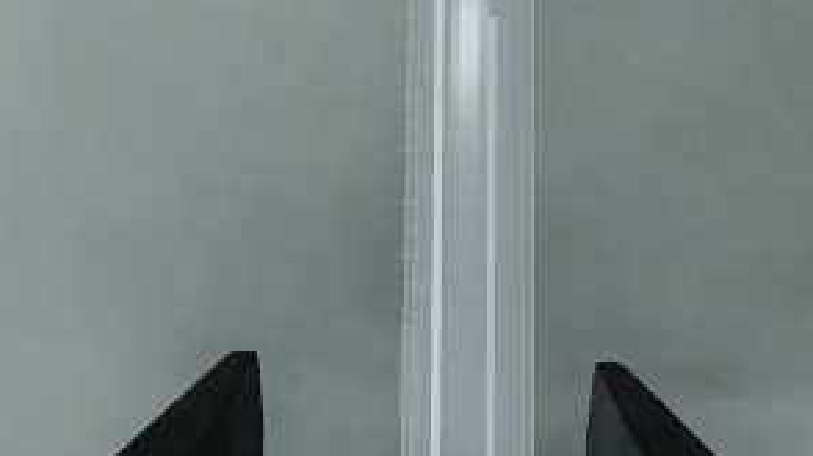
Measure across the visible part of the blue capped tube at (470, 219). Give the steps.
Physical span ≈ 1.5 cm
Edges: (406, 219), (533, 219)
Apparent span = 533 − 406 = 127 px
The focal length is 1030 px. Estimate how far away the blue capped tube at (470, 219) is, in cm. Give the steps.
Distance = focal length × physical span ÷ apparent span = 1030 × 1.5 ÷ 127 = 12.2 cm
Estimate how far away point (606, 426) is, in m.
0.102
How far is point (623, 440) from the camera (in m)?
0.094
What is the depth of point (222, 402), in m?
0.097
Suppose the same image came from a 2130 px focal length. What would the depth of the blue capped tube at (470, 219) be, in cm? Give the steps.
Distance = focal length × physical span ÷ apparent span = 2130 × 1.5 ÷ 127 = 25.2 cm
